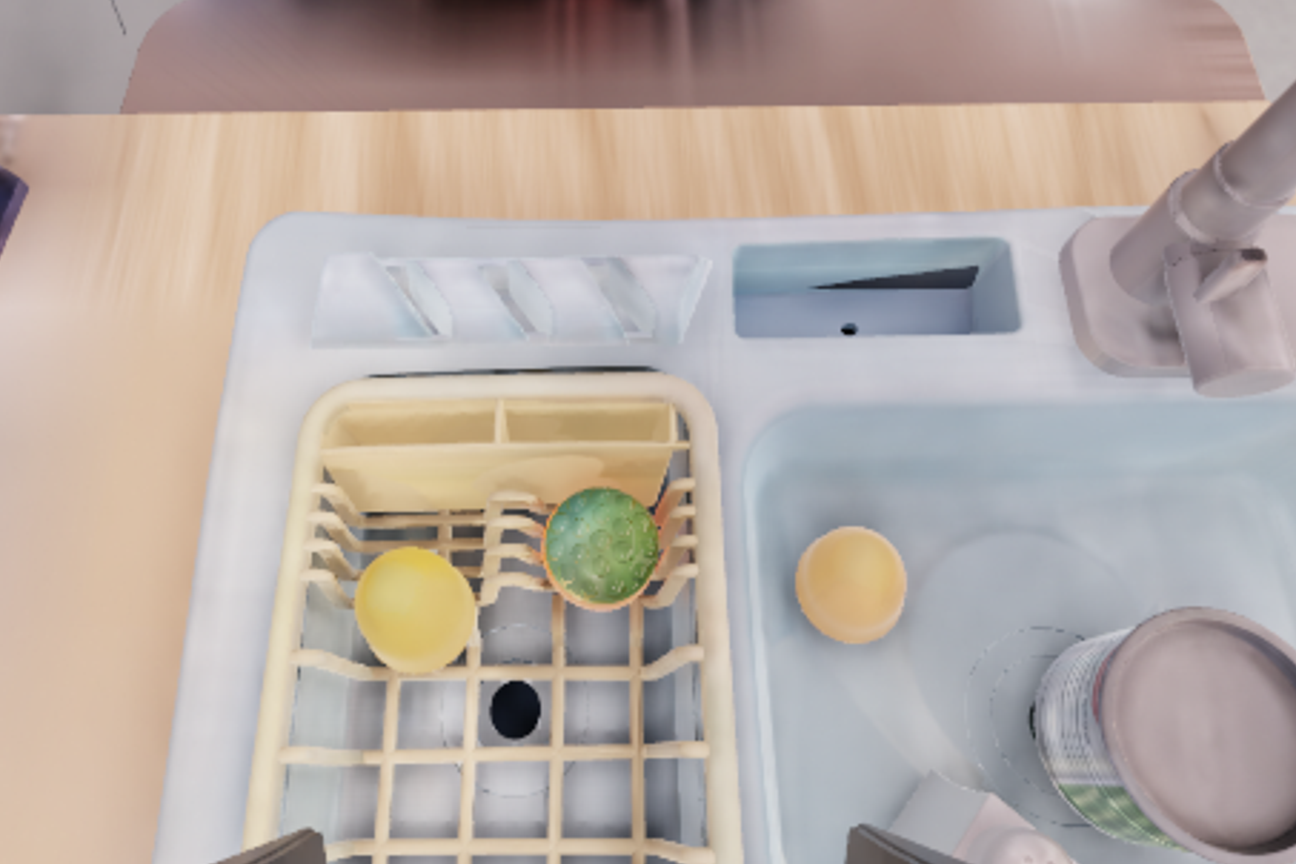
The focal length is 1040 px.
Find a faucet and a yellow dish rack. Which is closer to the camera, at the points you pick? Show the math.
Faucet: at (1248, 359), depth ~ 27.8 cm
Yellow dish rack: at (565, 450), depth ~ 31.8 cm
Depths: 27.8 < 31.8
Closer to the camera: faucet
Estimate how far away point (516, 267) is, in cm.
33.1
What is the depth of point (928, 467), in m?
0.364
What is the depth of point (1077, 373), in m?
0.332
